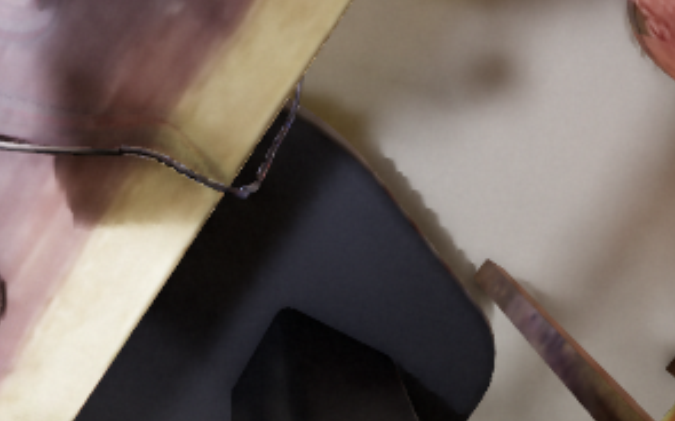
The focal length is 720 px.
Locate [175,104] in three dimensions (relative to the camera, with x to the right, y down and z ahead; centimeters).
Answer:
(-6.0, -3.9, 25.7)

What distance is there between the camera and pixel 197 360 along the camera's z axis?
2.950 ft

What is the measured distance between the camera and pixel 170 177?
0.868 ft

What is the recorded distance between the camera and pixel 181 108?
258 mm

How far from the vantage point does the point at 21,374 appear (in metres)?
0.279

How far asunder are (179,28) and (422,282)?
0.693m

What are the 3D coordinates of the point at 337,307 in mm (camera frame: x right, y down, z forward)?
(-5, 119, 903)

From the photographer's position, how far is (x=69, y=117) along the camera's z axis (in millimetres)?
253

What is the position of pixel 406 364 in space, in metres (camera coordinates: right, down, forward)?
(0.079, 0.192, 0.937)

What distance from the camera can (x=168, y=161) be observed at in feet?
0.814

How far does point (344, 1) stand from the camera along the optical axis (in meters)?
0.255

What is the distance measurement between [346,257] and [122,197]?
63.1cm

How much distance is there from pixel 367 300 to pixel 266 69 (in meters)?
0.670

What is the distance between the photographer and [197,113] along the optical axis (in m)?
0.259

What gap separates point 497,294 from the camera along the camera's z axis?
113.2 cm

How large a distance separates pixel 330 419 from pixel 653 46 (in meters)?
0.714
